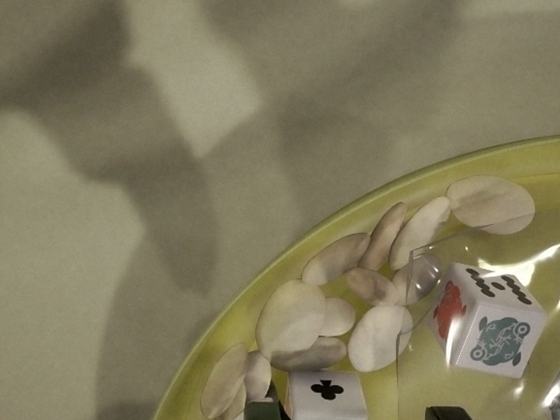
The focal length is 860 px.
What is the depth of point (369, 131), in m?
0.175
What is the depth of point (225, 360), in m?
0.183
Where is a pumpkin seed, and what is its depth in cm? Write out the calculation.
Position in the image: (278, 329)
Endpoints: (263, 308), (318, 336)
Span in the image = √((318 − 263)² + (336 − 308)²) = 62 px
Actual span ≈ 1.3 cm
Depth = focal length × actual span ÷ span in the image = 860 × 1.3 ÷ 62 = 18.0 cm
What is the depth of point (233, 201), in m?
0.180
